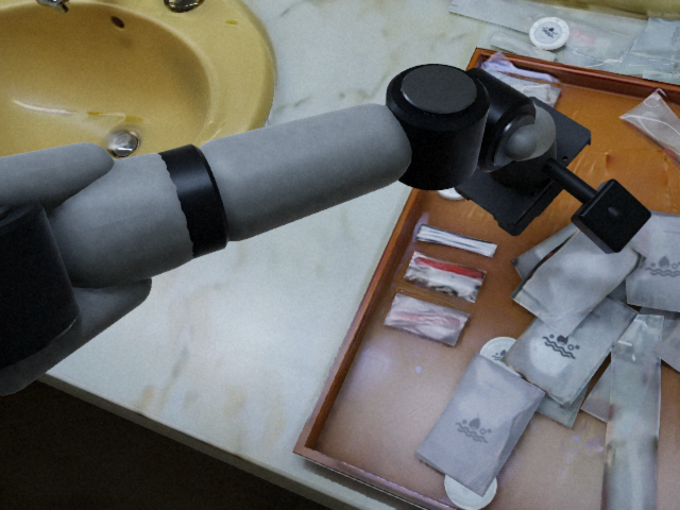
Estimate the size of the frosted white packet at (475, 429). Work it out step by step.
Real size ≈ 10.5 cm
Opposite edges: (448, 475), (511, 373)
Apparent size = √((511 - 448)² + (475 - 373)²) = 120 px
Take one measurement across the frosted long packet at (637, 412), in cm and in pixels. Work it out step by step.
Real size ≈ 4.0 cm
Opposite edges: (608, 411), (659, 413)
Apparent size = √((659 - 608)² + (413 - 411)²) = 51 px
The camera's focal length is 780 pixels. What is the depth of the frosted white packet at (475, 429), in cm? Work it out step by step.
Depth = focal length × real size / apparent size = 780 × 10.5 / 120 = 68.2 cm
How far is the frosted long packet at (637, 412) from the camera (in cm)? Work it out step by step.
Depth = focal length × real size / apparent size = 780 × 4.0 / 51 = 61.2 cm
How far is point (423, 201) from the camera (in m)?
0.794
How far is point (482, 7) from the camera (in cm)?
89.1
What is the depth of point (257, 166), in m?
0.433
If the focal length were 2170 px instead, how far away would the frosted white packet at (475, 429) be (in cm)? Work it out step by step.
Depth = focal length × real size / apparent size = 2170 × 10.5 / 120 = 189.9 cm
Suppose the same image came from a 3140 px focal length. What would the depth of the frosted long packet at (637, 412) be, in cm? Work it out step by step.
Depth = focal length × real size / apparent size = 3140 × 4.0 / 51 = 246.3 cm
